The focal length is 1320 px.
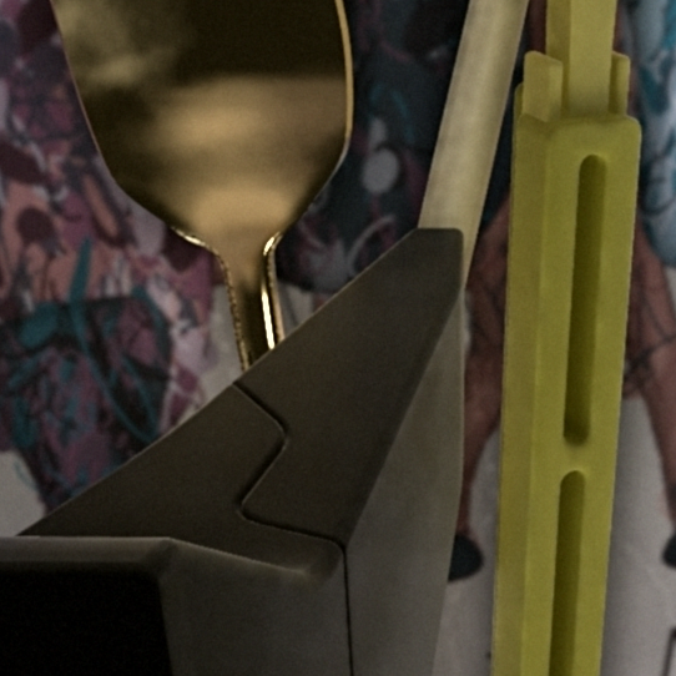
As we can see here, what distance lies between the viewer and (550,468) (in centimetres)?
12.3

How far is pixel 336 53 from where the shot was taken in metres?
0.117

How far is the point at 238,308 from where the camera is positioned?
0.403 feet

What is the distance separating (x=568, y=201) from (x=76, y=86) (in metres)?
0.046

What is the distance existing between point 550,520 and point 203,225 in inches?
1.69

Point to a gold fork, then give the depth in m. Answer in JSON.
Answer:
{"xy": [198, 56], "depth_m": 0.120}

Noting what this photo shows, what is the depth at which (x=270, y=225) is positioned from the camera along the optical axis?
0.122m

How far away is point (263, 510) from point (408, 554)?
18mm

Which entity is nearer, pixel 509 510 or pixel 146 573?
pixel 146 573

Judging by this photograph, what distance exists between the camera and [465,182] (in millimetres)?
120

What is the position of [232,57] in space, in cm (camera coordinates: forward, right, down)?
(11.9, -0.9, -2.5)

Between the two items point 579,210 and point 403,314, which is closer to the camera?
point 403,314

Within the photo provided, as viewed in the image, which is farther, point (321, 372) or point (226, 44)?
point (226, 44)

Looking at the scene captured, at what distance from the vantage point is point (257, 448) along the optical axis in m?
0.069

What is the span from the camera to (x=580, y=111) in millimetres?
111

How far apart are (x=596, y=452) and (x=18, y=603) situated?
0.093m

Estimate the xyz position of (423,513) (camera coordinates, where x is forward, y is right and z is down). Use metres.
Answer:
(0.083, 0.005, 0.011)

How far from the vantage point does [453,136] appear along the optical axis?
0.389ft
